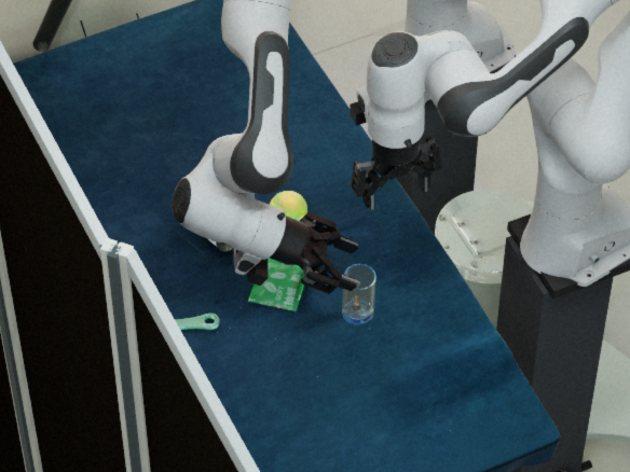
How much farther from the camera is the light green brush located at (196, 320) than the spot at pixel (48, 132)?
1.07m.
I'd like the distance from the camera to the spot at pixel (509, 275).
3.93m.
depth of the spot at pixel (178, 16)
4.23m.
For the spot at pixel (325, 121) and the spot at pixel (52, 421), how much farther from the camera is the first?
0.62m.
depth from camera for the spot at pixel (42, 79)
4.13m.
